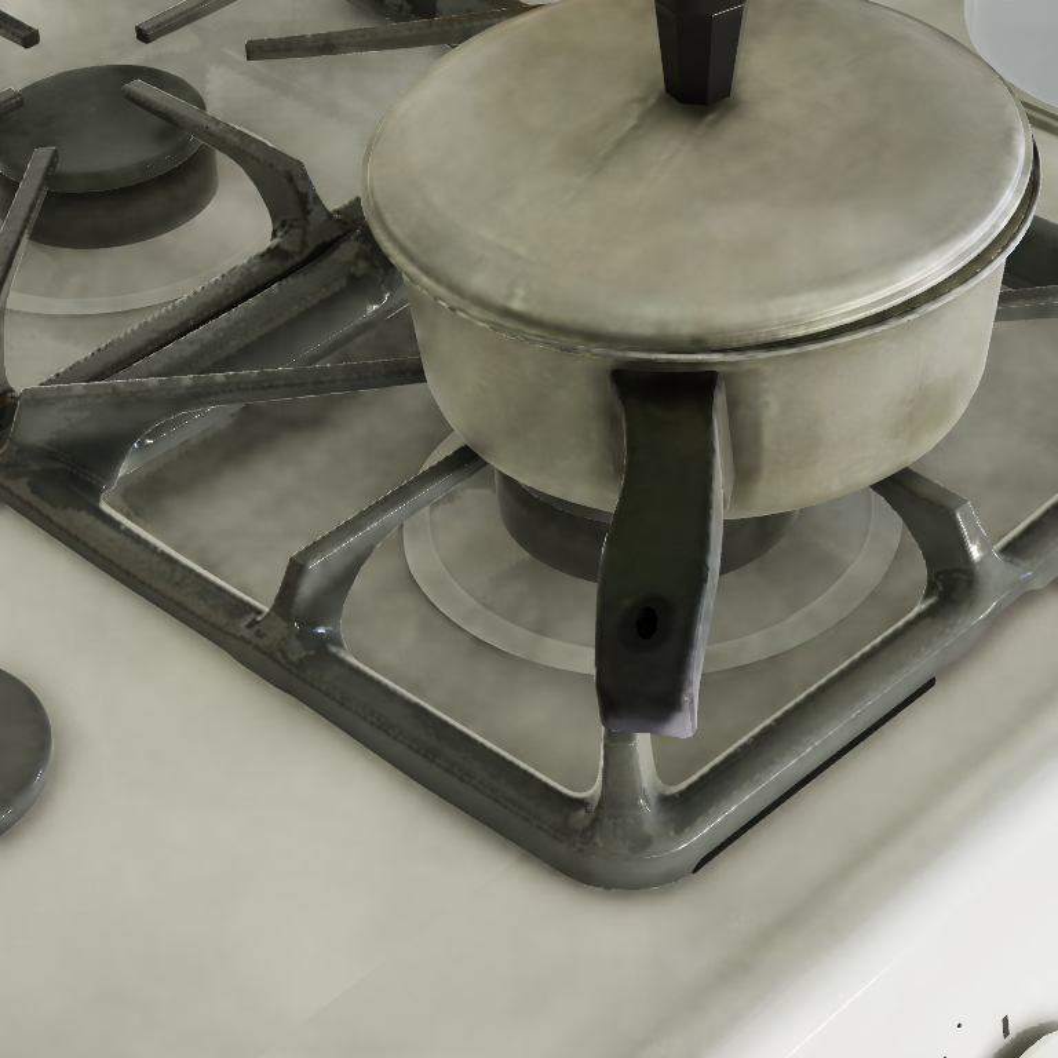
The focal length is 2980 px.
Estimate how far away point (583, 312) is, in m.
0.662
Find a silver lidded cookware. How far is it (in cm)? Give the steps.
Position in the image: (830, 208)
Edges: (359, 176), (1029, 176)
Apparent size = 1029 - 359 = 670 px
Physical size ~ 15.7 cm
Distance = focal length * physical size / apparent size = 2980 * 15.7 / 670 = 69.8 cm
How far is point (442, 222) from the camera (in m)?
0.687
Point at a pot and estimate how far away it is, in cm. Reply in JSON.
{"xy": [889, 367], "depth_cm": 68.0}
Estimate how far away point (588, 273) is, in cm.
66.6
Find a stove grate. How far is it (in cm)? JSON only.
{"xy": [104, 427], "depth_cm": 76.6}
